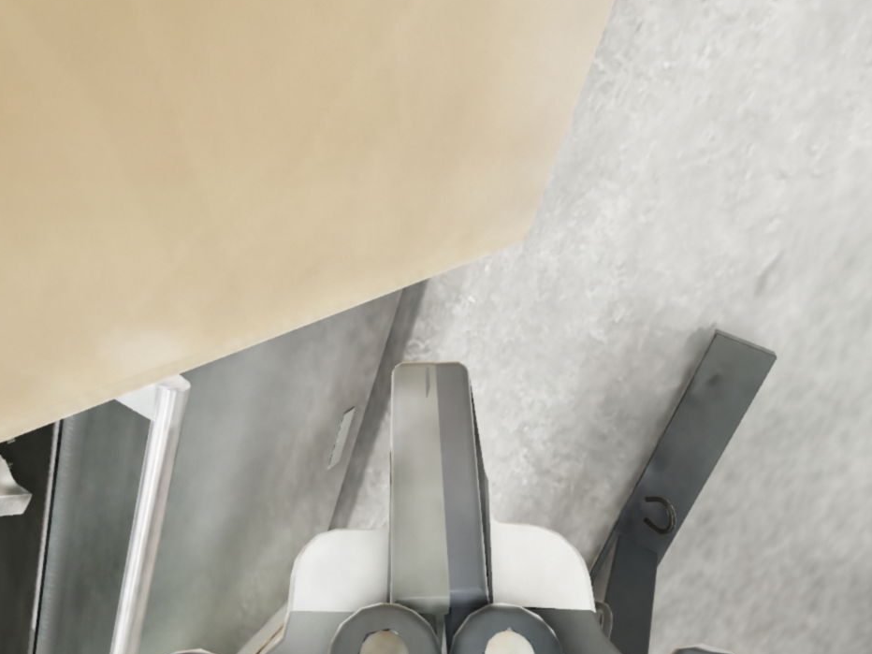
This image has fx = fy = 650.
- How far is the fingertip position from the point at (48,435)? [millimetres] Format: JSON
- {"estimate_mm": 315}
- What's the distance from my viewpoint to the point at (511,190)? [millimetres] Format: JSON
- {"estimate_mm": 124}
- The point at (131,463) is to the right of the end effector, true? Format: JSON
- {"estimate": false}
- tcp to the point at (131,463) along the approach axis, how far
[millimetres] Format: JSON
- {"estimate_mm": 172}
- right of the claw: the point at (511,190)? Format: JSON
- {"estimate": true}
